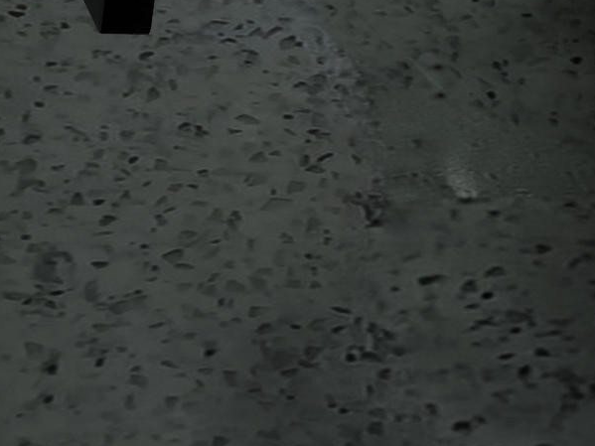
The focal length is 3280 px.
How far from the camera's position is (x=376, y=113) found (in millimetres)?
692

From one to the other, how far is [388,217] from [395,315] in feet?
0.106

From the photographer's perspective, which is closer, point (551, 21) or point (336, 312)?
point (336, 312)

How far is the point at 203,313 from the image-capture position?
0.638 m

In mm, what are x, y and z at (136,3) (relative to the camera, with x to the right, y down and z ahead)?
(-22, -30, 455)

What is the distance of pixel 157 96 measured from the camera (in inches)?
27.52

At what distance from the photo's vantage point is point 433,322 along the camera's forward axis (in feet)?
2.080

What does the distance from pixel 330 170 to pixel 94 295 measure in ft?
0.203

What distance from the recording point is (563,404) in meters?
0.613

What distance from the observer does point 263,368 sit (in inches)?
24.57

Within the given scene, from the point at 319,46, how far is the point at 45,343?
0.115m

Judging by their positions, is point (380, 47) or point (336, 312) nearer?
point (336, 312)

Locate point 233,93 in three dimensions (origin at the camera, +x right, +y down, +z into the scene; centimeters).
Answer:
(-1.4, -2.8, 69.9)

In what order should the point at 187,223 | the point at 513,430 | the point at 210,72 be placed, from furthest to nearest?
the point at 210,72, the point at 187,223, the point at 513,430

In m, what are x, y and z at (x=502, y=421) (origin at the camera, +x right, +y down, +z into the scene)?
(0.038, 0.037, 0.609)

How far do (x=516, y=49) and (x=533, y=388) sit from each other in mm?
116

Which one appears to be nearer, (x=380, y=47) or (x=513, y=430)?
(x=513, y=430)

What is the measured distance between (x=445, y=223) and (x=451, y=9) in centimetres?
7.9

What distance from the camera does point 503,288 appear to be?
64.2 cm

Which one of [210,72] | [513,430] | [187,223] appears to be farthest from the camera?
[210,72]

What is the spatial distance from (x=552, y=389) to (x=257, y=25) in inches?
5.52

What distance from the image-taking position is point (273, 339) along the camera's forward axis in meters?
0.631

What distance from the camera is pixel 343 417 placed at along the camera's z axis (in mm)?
612
